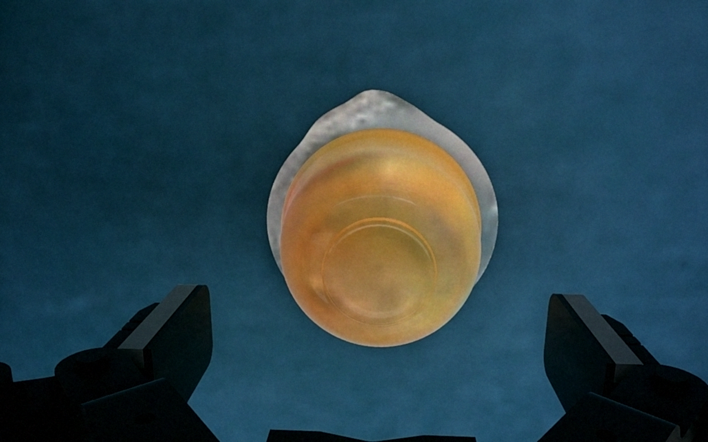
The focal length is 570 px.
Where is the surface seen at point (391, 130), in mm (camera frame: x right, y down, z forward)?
(14, -34, 216)

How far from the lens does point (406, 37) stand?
21.1 centimetres

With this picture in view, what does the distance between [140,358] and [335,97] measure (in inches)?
5.28

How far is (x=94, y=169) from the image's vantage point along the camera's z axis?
23.0 cm

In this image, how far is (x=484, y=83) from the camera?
0.213 metres

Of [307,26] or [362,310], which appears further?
[307,26]

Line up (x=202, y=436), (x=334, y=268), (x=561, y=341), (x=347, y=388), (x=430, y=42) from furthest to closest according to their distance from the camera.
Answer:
1. (x=347, y=388)
2. (x=430, y=42)
3. (x=334, y=268)
4. (x=561, y=341)
5. (x=202, y=436)

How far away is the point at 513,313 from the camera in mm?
237

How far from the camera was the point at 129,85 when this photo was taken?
221 mm

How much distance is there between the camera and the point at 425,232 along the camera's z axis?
17.6 cm

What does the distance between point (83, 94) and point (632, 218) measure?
0.716 feet

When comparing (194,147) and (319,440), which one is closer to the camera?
(319,440)

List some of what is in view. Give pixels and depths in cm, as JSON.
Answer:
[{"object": "small orange snack cup", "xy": [381, 208], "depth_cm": 17.5}]

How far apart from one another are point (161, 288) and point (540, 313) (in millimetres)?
158

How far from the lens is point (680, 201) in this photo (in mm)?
221

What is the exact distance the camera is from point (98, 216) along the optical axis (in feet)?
0.772

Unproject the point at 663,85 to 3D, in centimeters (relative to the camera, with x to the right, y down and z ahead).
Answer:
(11.3, -4.9, 21.0)

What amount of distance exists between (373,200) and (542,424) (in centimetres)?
14.2
